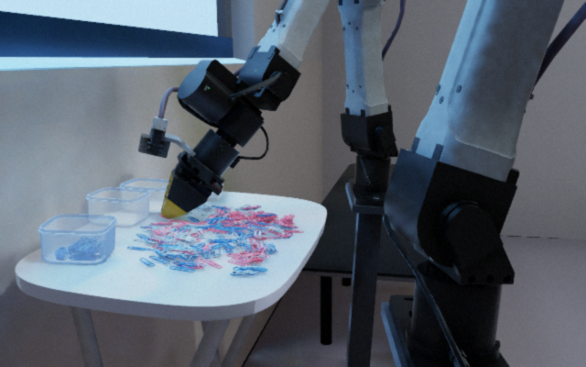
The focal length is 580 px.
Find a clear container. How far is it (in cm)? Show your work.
Position in the image: (75, 240)
Opposite edges: (40, 239), (115, 239)
Span in pixels = 115 − 40 = 75 px
Actual span ≈ 8.3 cm
Distance from the camera = focal length × actual span ÷ span in pixels = 580 × 8.3 ÷ 75 = 64.2 cm
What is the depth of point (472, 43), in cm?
38.6
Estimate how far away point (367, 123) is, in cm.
97.1
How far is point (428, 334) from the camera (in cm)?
41.8
